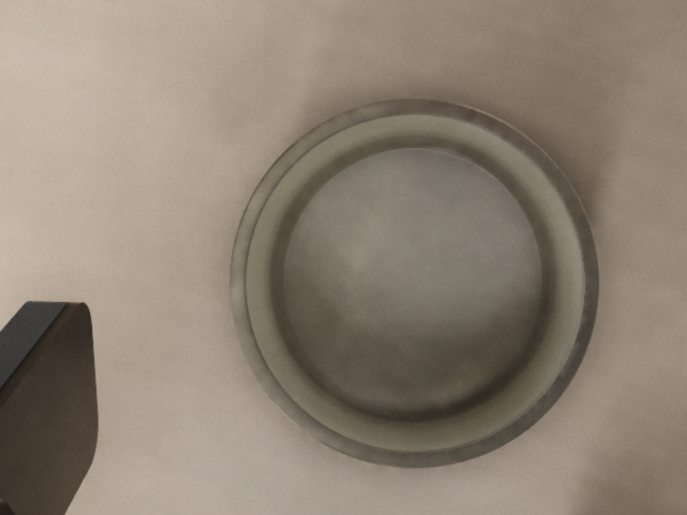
So how far is the dark grey-green cup at pixel <430, 243> from the surface at <583, 418> in centimetres? 4.2cm
So how far is the surface at <368, 213> from the surface at <596, 412> in centimetres? 5.5cm
So how far is the surface at <591, 84> from the surface at <56, 347> in centimetres? 11.8cm
So how far is the surface at <350, 122> from the surface at <639, 123> in centimetres? 6.2cm
How far does the camera sit from the dark grey-green cup at pixel <430, 243> in centimetres? 21.2cm
Need depth of the surface at <591, 84> from the camera. Answer in centimetres. 21.5cm
What's the range from the camera to the surface at <639, 123> in centimetres? 21.5cm
